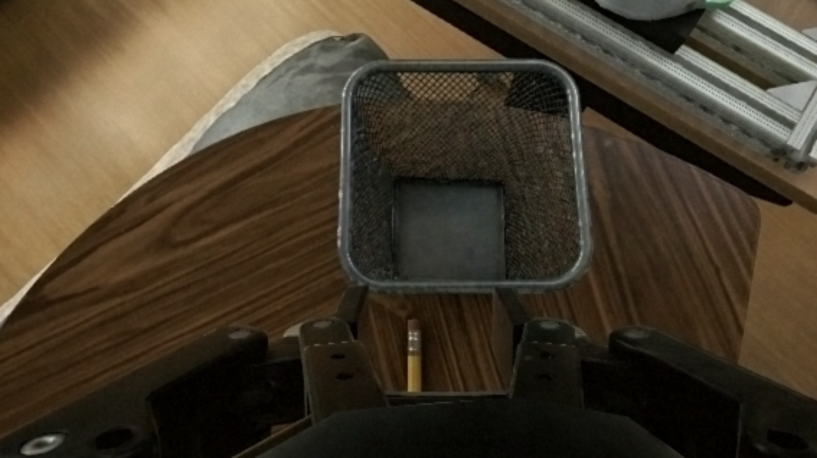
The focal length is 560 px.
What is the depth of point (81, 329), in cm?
31.8
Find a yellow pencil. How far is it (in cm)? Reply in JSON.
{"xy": [415, 331], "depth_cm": 31.1}
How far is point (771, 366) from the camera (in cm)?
125.3
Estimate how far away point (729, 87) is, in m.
0.538
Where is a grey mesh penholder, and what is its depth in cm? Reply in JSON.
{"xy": [451, 223], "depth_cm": 33.0}
